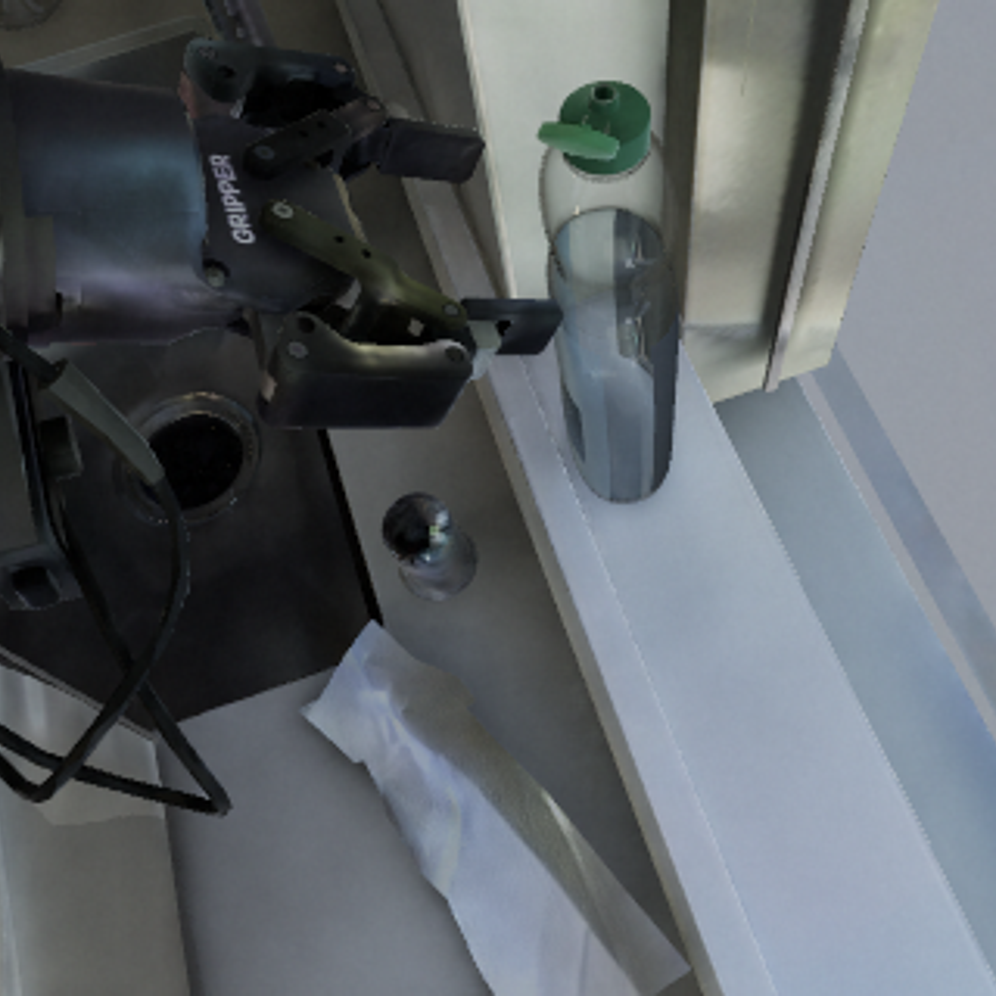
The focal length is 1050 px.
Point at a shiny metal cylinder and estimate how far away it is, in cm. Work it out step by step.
Pixel: (443, 546)
Edges: (398, 565), (457, 526)
Size in the image = √((457 − 398)² + (565 − 526)²) = 71 px
True size ≈ 3.7 cm
Depth = focal length × true size ÷ size in the image = 1050 × 3.7 ÷ 71 = 54.7 cm
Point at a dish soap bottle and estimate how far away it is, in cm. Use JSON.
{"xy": [624, 331], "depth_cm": 39.3}
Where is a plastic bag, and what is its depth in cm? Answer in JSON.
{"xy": [574, 913], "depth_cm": 48.5}
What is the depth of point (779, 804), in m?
0.447
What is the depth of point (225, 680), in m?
0.768
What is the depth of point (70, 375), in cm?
26.9
